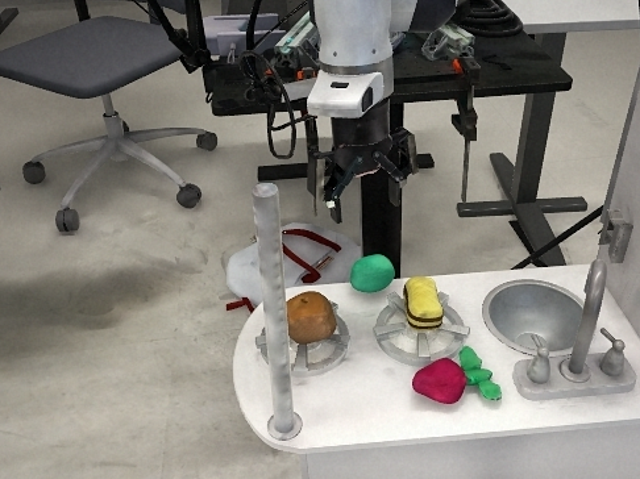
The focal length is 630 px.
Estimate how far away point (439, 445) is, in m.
0.804
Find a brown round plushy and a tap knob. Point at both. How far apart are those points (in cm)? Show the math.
Brown round plushy: pixel (306, 320), depth ≈ 85.1 cm
Tap knob: pixel (607, 365), depth ≈ 82.3 cm
Gap in the image plane ≈ 40.2 cm
Depth gap = 85.1 - 82.3 = 2.8 cm
Distance = √(gap in the image plane² + depth gap²) = √(40.2² + 2.8²) = 40.3 cm
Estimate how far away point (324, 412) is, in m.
0.815
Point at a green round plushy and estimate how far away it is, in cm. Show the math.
Pixel: (382, 274)
Opposite edges: (350, 273), (394, 273)
Size in the image = 394 - 350 = 44 px
True size ≈ 6.9 cm
Depth = focal length · true size / size in the image = 630 · 6.9 / 44 = 98.8 cm
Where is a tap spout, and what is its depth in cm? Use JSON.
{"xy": [591, 287], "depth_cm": 76.7}
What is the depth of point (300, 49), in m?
1.068
